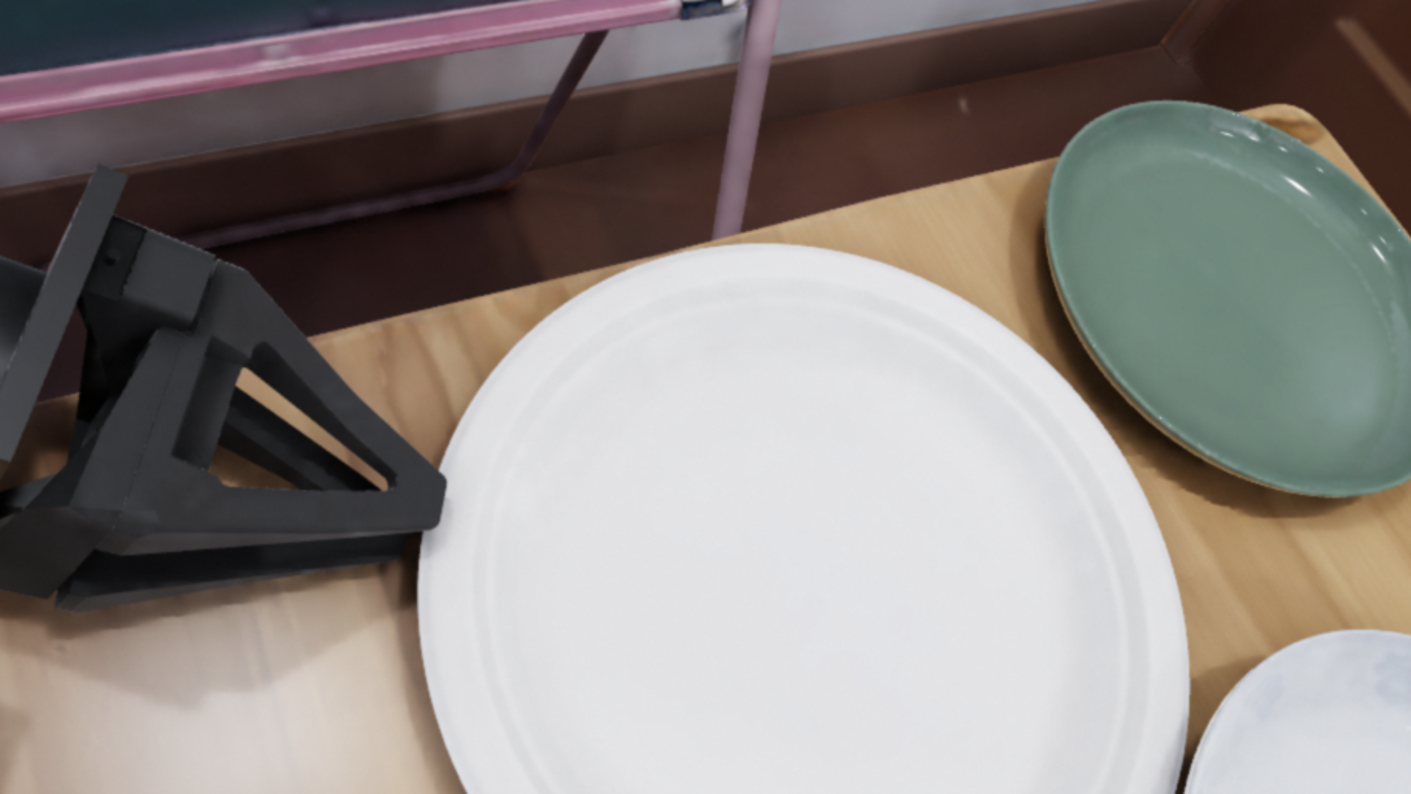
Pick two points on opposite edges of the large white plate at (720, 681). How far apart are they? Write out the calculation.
Physical size ≈ 23.0 cm
Edges: (417, 607), (1181, 607)
Apparent size = 1181 - 417 = 764 px
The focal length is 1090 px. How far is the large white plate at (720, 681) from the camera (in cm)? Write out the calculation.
Distance from the camera = focal length * physical size / apparent size = 1090 * 23.0 / 764 = 32.8 cm
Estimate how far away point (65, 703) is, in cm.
26.9
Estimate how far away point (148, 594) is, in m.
0.26
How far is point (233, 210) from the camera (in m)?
1.08
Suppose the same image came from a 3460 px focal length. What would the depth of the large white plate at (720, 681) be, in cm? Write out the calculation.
Distance from the camera = focal length * physical size / apparent size = 3460 * 23.0 / 764 = 104.2 cm
